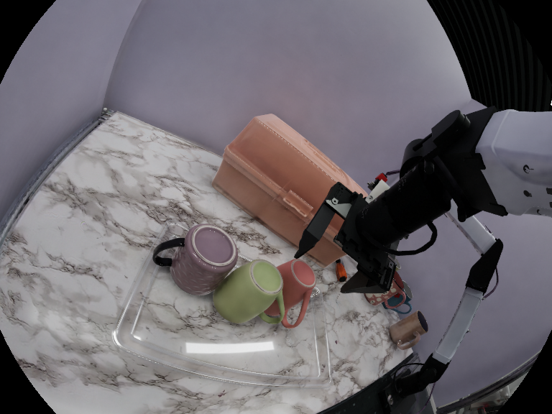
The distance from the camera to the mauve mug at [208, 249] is 275 millimetres.
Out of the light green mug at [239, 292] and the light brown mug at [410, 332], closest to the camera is the light green mug.
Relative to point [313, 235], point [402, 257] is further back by 532 millimetres.
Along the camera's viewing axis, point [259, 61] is 487 millimetres out.
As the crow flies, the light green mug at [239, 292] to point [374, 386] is 446 millimetres.
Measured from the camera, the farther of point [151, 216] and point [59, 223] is point [151, 216].
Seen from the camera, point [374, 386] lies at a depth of 339 millimetres.
